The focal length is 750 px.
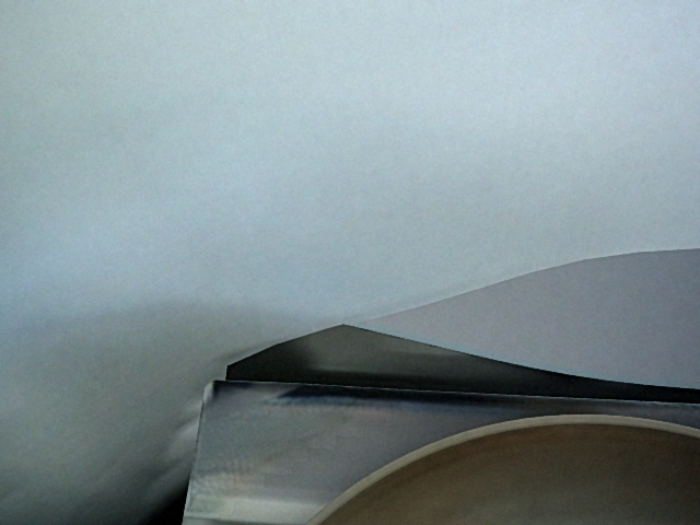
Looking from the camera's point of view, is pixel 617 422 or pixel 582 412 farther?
pixel 582 412

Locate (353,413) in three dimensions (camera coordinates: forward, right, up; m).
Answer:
(0.217, 0.001, -0.044)

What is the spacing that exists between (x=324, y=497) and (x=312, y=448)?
14 millimetres

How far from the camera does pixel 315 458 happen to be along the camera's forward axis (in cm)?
21.3

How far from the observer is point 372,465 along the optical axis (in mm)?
211

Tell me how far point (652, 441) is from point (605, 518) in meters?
0.02

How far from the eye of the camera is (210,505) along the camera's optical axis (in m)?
0.21

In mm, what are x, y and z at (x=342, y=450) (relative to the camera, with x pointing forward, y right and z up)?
(213, -2, -53)

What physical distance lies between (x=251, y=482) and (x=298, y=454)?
0.01 metres

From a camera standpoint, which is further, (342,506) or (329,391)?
(329,391)

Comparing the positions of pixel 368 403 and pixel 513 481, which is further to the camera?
pixel 368 403

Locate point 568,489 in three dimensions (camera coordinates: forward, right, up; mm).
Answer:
(189, 55, -57)

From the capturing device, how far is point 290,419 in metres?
0.22

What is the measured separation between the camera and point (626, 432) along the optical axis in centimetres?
18.2

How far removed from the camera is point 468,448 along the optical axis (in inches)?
7.29

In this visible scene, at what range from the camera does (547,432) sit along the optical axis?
0.18m

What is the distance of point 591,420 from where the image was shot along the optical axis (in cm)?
18.2

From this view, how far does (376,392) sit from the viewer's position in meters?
0.22
